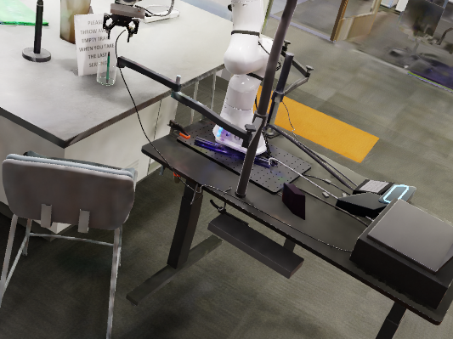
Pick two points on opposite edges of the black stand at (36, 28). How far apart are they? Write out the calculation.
Real span ≈ 22.7 cm
Edge pixels: (36, 7), (36, 62)
Apparent span = 62 - 7 = 55 px
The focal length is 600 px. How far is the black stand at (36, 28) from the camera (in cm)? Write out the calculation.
Depth = focal length * real span / apparent span = 600 * 22.7 / 55 = 247.6 cm
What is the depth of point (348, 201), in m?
2.16
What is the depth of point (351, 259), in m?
1.94
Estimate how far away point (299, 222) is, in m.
2.05
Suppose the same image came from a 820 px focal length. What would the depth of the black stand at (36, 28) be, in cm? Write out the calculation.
Depth = focal length * real span / apparent span = 820 * 22.7 / 55 = 338.4 cm
